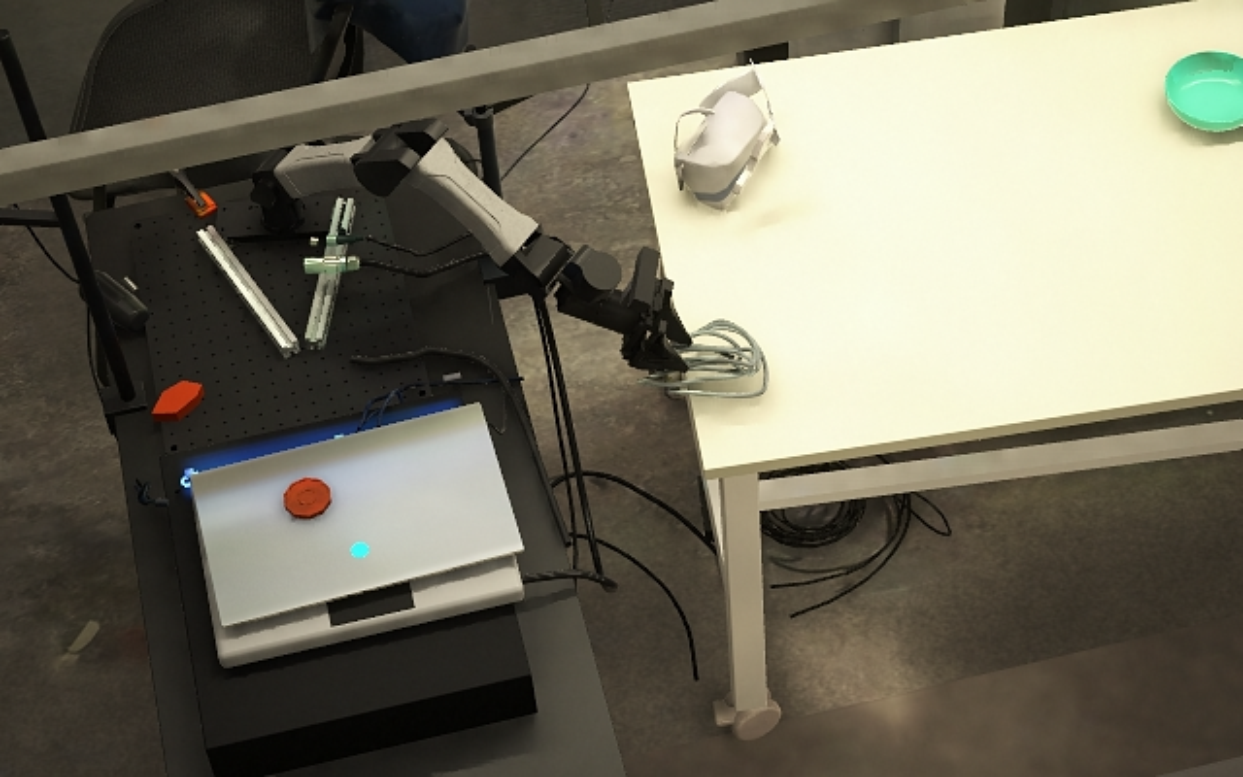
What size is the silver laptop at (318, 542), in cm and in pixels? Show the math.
Real span ~ 40.5 cm
Opposite edges: (204, 569), (508, 499)
Span in pixels = sqrt((508 - 204)**2 + (569 - 499)**2) = 312 px
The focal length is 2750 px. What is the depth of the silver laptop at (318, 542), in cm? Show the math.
Distance from the camera = focal length * real span / span in pixels = 2750 * 40.5 / 312 = 357.0 cm
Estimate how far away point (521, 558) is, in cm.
371.3
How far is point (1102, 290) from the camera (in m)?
3.943
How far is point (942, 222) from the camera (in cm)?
404.2
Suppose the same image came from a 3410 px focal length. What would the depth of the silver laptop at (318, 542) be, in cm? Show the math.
Distance from the camera = focal length * real span / span in pixels = 3410 * 40.5 / 312 = 442.6 cm
